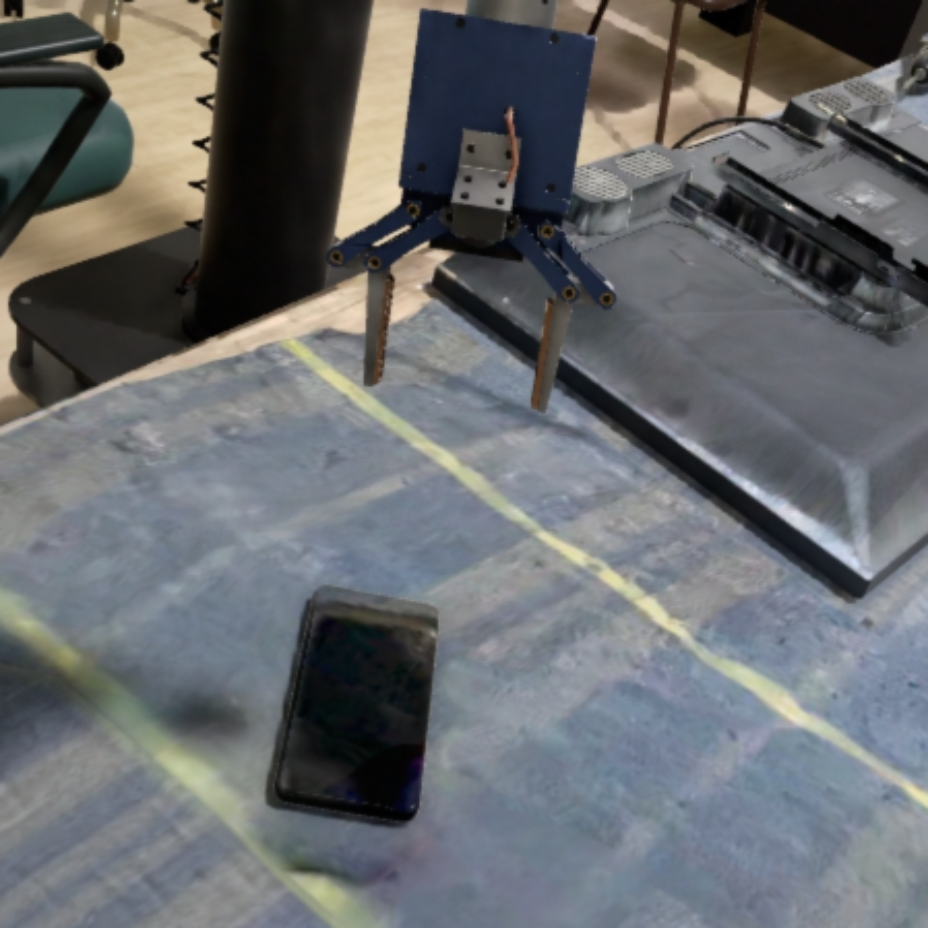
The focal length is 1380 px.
What would you say the width of the smartphone is in centimeters? Number only. 7.7
